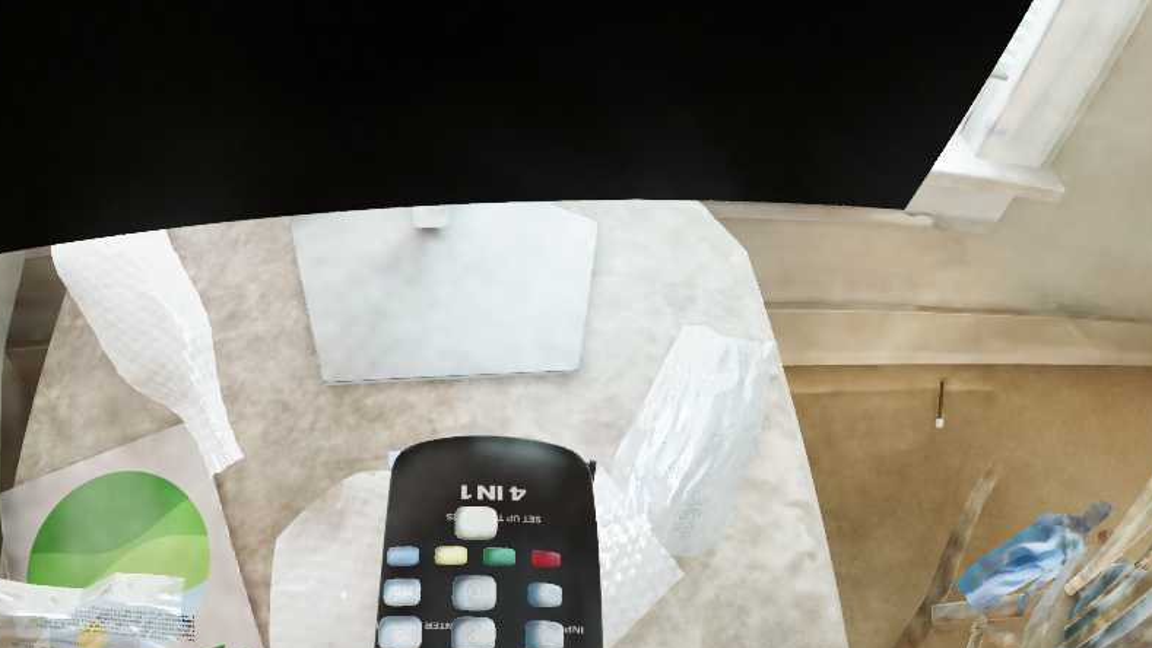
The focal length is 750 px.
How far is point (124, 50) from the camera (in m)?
0.30
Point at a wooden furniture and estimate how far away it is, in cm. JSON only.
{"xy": [1037, 645], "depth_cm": 54.8}
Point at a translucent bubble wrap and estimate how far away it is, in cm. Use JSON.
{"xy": [155, 334], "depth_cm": 45.9}
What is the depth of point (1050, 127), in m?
0.64
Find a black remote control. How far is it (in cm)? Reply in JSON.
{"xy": [459, 540], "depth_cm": 14.9}
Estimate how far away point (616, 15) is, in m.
0.30
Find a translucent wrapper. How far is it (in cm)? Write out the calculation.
Position in the image: (685, 425)
Endpoints: (635, 419), (750, 457)
Size in pixels = √((750 − 635)² + (457 − 419)²) = 121 px
Actual size ≈ 7.7 cm
Depth = focal length × actual size / size in pixels = 750 × 7.7 / 121 = 47.7 cm
